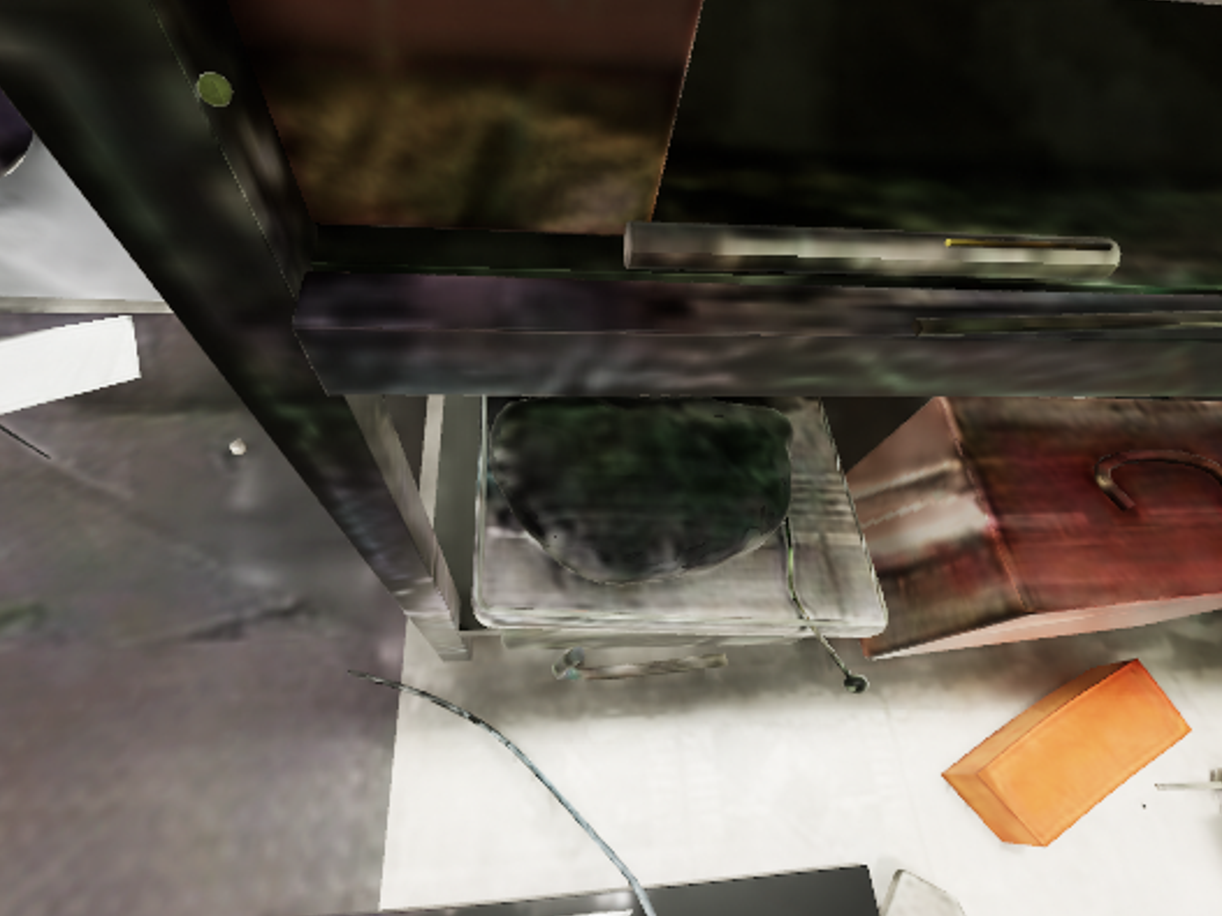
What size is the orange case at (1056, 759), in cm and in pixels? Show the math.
Real span ≈ 30.9 cm
Edge pixels: (980, 820), (1154, 682)
Apparent span = √((1154 - 980)² + (820 - 682)²) = 222 px
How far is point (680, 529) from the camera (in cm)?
45.3
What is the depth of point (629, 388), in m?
0.222
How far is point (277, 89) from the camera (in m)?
0.166
